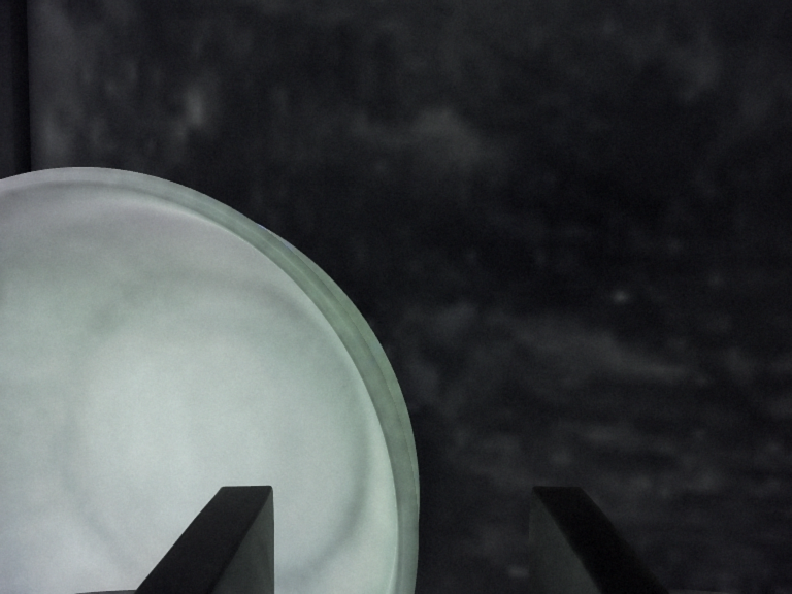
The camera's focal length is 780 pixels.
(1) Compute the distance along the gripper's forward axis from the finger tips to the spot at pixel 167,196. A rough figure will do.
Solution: Still 2 cm.
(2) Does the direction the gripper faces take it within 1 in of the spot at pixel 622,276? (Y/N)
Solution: N
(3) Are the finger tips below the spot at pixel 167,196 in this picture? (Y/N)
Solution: Y.
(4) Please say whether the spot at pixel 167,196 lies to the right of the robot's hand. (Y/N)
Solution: N
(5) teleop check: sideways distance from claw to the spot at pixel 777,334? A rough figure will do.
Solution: Something like 7 cm right.
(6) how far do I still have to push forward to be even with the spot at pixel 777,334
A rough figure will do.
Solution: 5 cm forward.
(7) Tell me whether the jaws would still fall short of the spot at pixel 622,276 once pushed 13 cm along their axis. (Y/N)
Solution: N
